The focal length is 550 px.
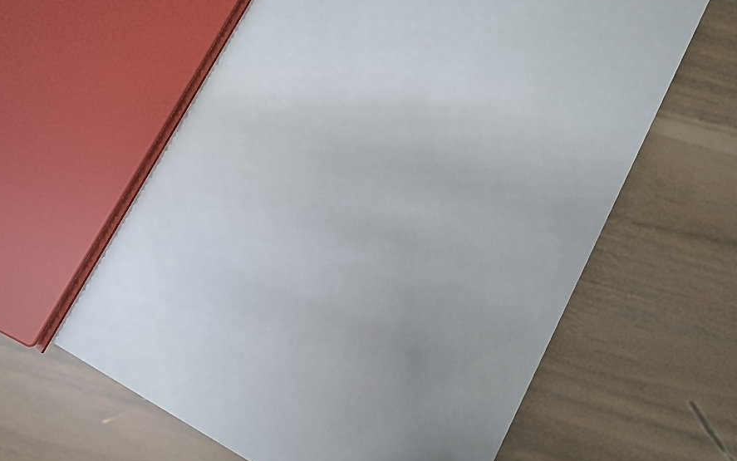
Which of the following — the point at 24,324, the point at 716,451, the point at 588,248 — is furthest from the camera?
the point at 716,451

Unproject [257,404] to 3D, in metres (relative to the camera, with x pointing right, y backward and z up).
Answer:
(-0.037, -0.181, -0.057)

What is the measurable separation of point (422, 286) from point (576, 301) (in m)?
0.079

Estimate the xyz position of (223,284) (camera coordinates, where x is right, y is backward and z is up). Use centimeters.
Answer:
(-4.9, -18.3, -1.8)

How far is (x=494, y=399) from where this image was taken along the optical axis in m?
0.190

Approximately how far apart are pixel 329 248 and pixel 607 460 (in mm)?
141

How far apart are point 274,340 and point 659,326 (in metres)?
0.157

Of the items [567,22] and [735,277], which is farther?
[735,277]

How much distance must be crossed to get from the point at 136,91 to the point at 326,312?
0.100m

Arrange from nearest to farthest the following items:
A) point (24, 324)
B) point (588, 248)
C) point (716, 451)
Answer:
point (24, 324), point (588, 248), point (716, 451)

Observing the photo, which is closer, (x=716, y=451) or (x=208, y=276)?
(x=208, y=276)

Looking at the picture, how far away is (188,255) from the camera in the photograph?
0.599 feet

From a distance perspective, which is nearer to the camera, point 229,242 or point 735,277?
point 229,242

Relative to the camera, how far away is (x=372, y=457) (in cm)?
18.4

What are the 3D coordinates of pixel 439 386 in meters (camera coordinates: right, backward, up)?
(0.023, -0.188, -0.052)

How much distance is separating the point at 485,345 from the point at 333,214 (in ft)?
0.221

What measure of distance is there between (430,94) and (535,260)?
68 millimetres

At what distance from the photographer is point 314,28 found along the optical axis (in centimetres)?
19.4

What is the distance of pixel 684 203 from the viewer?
24.3 cm

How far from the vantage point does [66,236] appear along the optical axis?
0.173 metres

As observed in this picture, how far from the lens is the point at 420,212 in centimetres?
19.2

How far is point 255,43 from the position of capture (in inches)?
7.53

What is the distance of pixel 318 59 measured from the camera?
0.193 m
